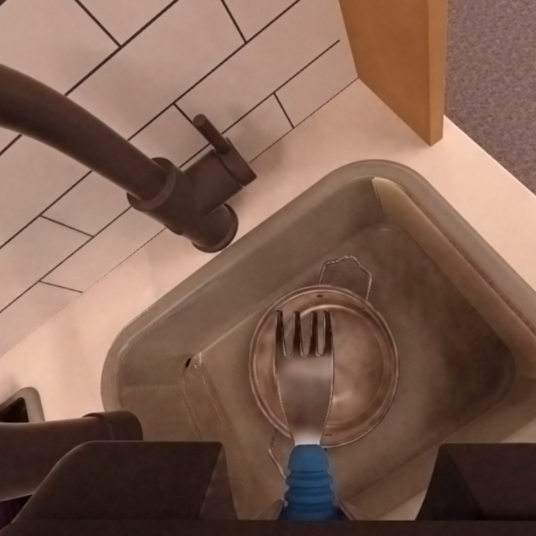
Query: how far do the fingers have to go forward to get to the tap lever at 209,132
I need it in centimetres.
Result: ~9.2 centimetres
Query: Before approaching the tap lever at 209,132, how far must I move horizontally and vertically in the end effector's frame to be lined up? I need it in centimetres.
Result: 4.8 centimetres to the left; 13.7 centimetres up
